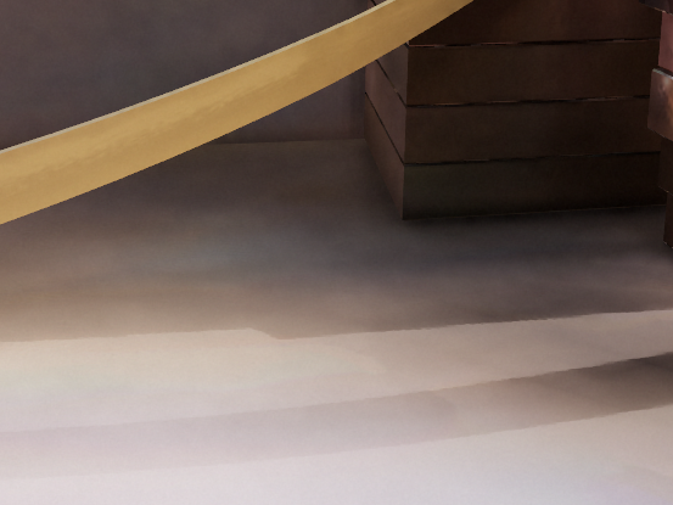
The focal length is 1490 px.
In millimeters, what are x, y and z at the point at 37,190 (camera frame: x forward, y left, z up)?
(347, 70, 15)

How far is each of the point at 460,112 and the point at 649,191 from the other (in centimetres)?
7.7

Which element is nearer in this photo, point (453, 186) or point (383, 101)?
point (453, 186)

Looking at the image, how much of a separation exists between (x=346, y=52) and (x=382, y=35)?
0.012 metres

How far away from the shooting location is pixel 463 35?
48.6 centimetres

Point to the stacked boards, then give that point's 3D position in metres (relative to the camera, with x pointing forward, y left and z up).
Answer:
[446, 76], at (0.488, -0.036, 0.058)

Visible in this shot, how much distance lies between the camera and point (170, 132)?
35.7cm

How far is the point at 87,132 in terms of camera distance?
1.118ft

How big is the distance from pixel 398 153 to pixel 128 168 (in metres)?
0.168

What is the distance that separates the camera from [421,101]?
0.489 metres

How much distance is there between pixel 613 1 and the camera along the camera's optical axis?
49.6 centimetres

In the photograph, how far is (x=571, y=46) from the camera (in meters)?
0.497

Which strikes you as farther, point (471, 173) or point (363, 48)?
point (471, 173)

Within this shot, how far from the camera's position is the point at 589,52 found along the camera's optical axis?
1.639ft

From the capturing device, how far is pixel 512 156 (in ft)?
1.653

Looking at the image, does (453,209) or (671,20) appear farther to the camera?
(453,209)

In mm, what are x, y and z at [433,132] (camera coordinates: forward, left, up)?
(493, -32, 40)

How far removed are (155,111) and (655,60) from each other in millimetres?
221
